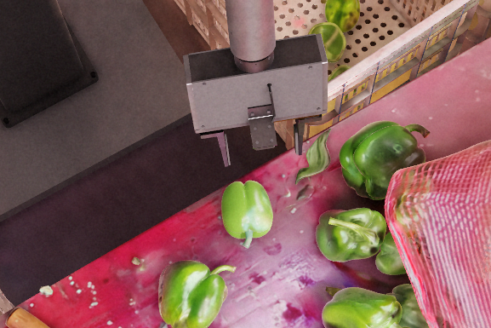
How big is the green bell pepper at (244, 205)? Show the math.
True size: about 7.5 cm
Opposite edges: (240, 181), (251, 237)
Size in the image = sqrt((251 - 240)^2 + (237 - 181)^2) = 57 px
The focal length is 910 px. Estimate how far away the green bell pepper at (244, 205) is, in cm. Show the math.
Depth = focal length * true size / size in the image = 910 * 7.5 / 57 = 119.7 cm
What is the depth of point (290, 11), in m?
1.720
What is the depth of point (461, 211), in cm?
97.7
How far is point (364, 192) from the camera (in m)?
1.195
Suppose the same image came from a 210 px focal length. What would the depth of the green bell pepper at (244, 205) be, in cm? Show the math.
Depth = focal length * true size / size in the image = 210 * 7.5 / 57 = 27.6 cm
